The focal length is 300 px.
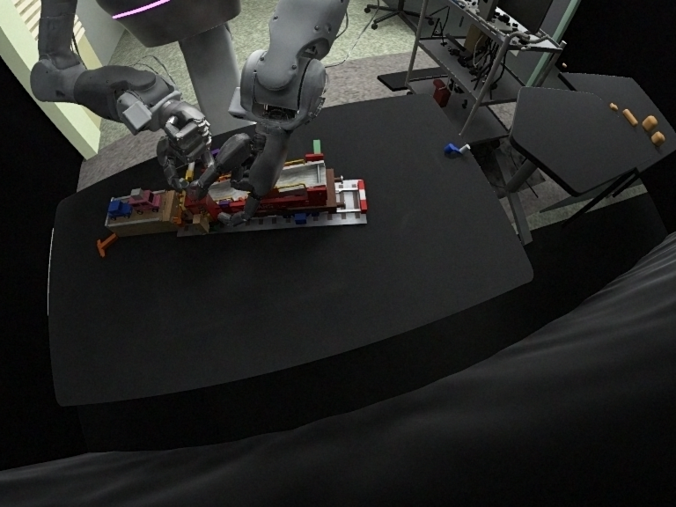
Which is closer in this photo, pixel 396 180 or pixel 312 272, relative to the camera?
pixel 312 272

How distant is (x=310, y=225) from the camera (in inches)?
24.41

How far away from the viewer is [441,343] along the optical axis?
1186 mm

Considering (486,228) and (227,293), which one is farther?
(486,228)

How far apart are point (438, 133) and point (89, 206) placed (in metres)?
0.981

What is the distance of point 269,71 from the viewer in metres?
0.324

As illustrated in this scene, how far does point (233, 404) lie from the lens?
107.9 cm

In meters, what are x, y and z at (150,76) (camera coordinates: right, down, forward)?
(-0.340, -0.321, 0.411)

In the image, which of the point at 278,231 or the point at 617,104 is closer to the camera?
the point at 278,231

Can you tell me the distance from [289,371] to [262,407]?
0.607 feet

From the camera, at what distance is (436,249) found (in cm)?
61.3

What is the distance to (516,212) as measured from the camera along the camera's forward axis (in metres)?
1.397

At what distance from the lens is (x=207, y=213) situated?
1.783 feet

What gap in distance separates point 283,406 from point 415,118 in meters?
1.111

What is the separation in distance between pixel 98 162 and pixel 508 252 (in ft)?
7.434

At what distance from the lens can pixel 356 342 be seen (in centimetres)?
54.4

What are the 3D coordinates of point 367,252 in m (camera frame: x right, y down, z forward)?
(0.059, -0.003, 0.608)
